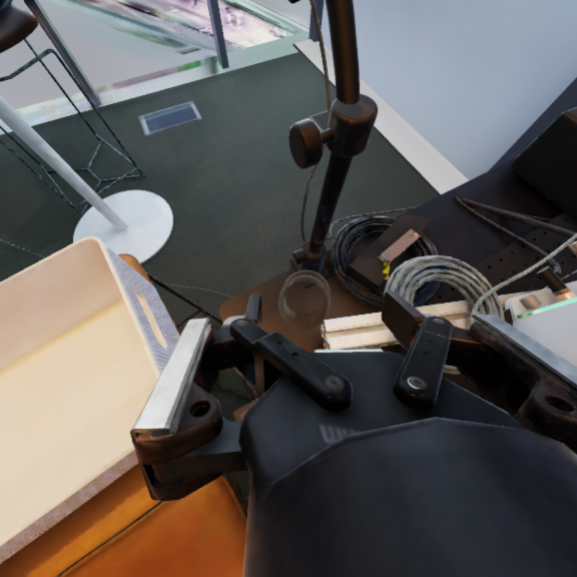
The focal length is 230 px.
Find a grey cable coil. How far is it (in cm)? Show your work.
Position in the image: (405, 273)
Edges: (387, 278), (489, 284)
Size in the image = √((489 − 387)² + (284 − 278)²) = 102 px
Real size ≈ 12.0 cm
Distance from the camera = focal length × real size ÷ size in the image = 230 × 12.0 ÷ 102 = 27.1 cm
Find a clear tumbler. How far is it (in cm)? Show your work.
Position in the image: (299, 301)
Edges: (278, 300), (330, 300)
Size in the image = 330 − 278 = 52 px
Real size ≈ 6.7 cm
Distance from the camera = focal length × real size ÷ size in the image = 230 × 6.7 ÷ 52 = 29.6 cm
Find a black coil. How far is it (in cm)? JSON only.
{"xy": [379, 224], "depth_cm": 39.6}
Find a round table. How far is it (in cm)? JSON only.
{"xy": [135, 234], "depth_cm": 139.7}
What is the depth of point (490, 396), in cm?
10.2
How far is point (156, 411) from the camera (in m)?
0.065
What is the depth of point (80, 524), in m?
0.329
